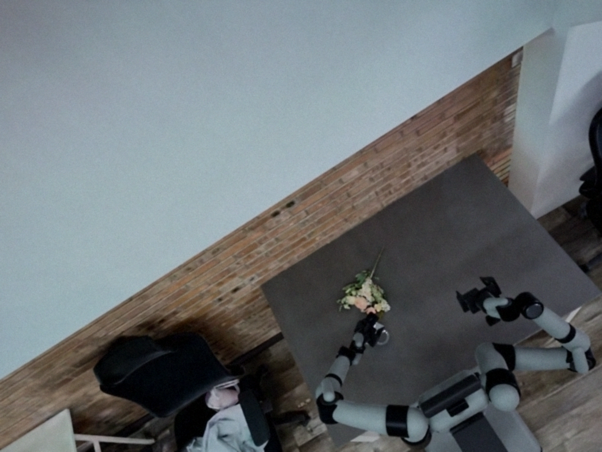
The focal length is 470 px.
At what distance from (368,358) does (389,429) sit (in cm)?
65.3

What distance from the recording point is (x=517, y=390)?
1369 millimetres

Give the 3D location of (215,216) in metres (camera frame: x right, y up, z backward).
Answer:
(-0.283, 0.032, -1.541)

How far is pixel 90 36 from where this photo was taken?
36.65 inches

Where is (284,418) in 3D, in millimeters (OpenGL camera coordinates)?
(-91, -1086, -2632)

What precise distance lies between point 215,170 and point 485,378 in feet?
3.378

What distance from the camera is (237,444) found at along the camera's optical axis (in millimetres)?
2237

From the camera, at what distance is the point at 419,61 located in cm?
140.7

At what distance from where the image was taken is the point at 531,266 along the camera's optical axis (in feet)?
6.312

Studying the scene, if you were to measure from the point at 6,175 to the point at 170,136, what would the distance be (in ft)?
1.264

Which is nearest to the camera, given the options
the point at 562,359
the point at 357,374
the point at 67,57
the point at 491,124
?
the point at 67,57

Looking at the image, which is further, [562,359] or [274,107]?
[562,359]

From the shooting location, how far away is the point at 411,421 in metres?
1.318

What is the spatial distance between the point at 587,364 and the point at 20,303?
1760mm

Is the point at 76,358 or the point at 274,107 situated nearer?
the point at 274,107

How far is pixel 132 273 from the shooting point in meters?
1.577

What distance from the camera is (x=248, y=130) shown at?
131.5 cm
